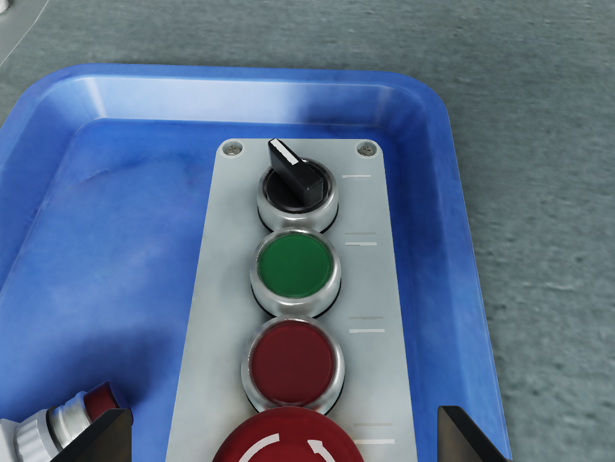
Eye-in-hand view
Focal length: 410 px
Operator: Compare the depth of the control box at pixel (318, 233) and point (352, 23); which is closer to the camera?
Robot: the control box at pixel (318, 233)
Operator: Identify whichever of point (286, 302) and point (44, 379) lies farther from the camera.
Robot: point (44, 379)
Operator: Farther one, point (596, 177) or point (475, 293)?
Robot: point (596, 177)
Operator: Say how much deeper point (21, 277) sits than point (475, 376).
Robot: 5.1 centimeters
Operator: How far would I have to move to get from point (44, 379) to the control box at pixel (318, 233) in a straight line?
Robot: 14.9 centimeters
Operator: If I drew a straight line from point (21, 277) to point (352, 23), how long would it be?
Robot: 29.3 centimeters
Operator: Estimate, in the real 3D scene, the distance from point (475, 293) to point (286, 302).
Robot: 10.0 centimeters
Operator: Please estimate how far point (596, 177) lies from point (475, 376).
Robot: 16.8 centimeters
